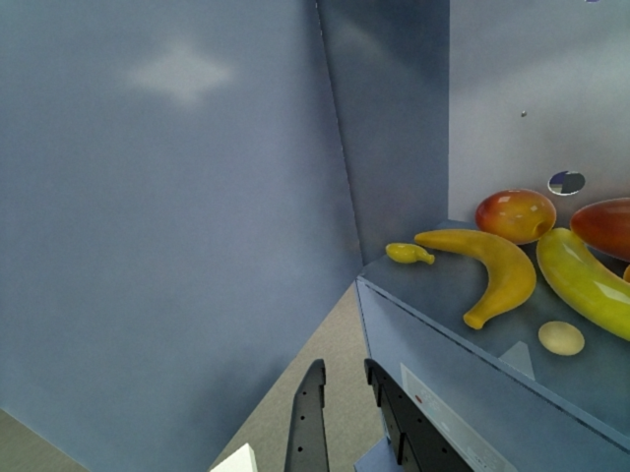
the small yellow toy fruit at (413, 254) depth: 26.3 centimetres
the ripe banana at (510, 272) range from camera: 17.9 centimetres
the beige toy food at (565, 343) depth estimate: 13.1 centimetres
the spot at pixel (493, 224) distance from lens: 24.5 centimetres
the spot at pixel (571, 289) depth: 15.6 centimetres
sensor-to-spot at pixel (607, 241) distance: 18.6 centimetres
